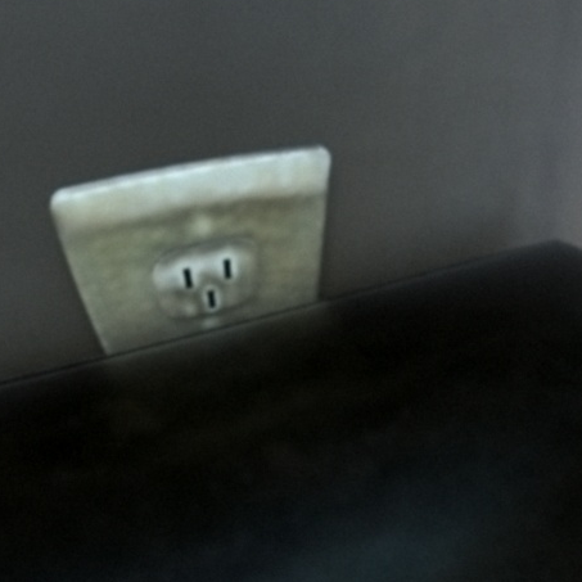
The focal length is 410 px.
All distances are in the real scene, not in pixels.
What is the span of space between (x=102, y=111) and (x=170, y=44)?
2.3 cm

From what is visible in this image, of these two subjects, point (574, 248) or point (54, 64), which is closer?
point (54, 64)

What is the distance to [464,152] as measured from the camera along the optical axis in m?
0.143

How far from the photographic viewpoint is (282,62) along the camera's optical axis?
0.096 meters

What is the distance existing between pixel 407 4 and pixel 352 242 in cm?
8.6

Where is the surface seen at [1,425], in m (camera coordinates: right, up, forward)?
(-0.069, -0.033, 0.079)

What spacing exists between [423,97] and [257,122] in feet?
0.186

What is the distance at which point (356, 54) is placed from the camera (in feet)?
0.332

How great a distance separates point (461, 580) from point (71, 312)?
12.6 cm

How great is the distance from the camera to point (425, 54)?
0.108 meters

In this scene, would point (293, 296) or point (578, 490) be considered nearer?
point (578, 490)

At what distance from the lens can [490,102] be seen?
0.130 meters

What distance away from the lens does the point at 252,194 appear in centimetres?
11.4

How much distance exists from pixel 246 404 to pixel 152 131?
6.9cm

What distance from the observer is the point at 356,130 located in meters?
0.119

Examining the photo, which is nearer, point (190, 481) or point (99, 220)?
point (190, 481)

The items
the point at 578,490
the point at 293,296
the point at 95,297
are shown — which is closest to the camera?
the point at 578,490

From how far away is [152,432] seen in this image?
0.079 metres

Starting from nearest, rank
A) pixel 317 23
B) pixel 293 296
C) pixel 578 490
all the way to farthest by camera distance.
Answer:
pixel 578 490 → pixel 317 23 → pixel 293 296

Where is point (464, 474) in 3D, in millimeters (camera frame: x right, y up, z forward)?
(31, -35, 67)

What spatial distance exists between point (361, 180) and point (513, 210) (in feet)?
0.326

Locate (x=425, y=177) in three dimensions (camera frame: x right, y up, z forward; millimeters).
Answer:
(50, 42, 144)

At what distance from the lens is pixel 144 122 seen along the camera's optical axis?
0.094 meters
